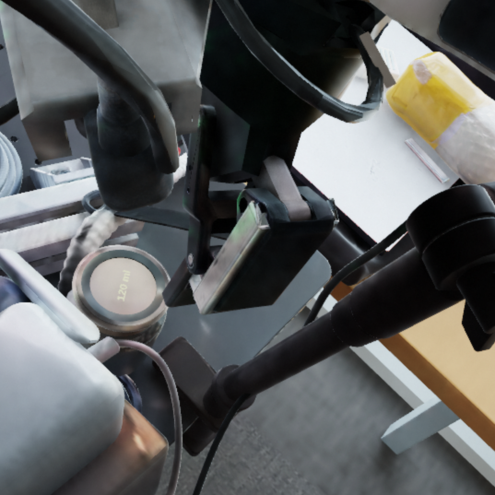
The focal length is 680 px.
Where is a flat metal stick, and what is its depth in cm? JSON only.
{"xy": [435, 170], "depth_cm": 67.7}
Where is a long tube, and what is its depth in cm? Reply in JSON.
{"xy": [462, 127], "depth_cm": 65.9}
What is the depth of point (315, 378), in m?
1.385
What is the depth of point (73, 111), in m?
0.135
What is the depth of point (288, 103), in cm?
22.0
